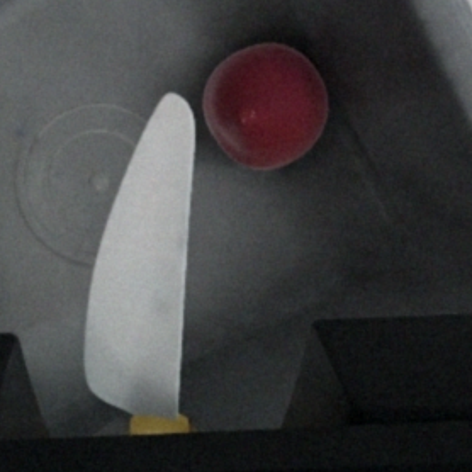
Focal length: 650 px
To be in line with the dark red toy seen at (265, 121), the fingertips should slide three centimetres right.
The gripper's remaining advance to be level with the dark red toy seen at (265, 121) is seven centimetres.
